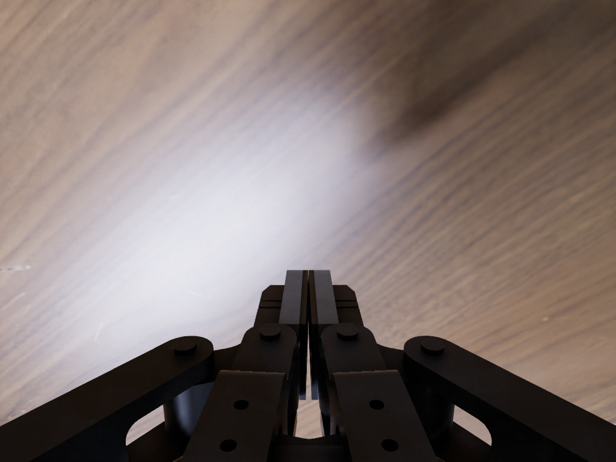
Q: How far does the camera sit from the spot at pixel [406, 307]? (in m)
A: 0.241 metres
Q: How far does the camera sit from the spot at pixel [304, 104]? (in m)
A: 0.205 metres
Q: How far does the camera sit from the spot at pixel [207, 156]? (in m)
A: 0.216 metres
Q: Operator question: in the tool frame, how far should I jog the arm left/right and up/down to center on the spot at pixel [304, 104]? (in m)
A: Left: 0.002 metres, up: 0.056 metres
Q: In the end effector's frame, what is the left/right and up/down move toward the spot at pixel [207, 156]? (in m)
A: Left: 0.046 metres, up: 0.033 metres
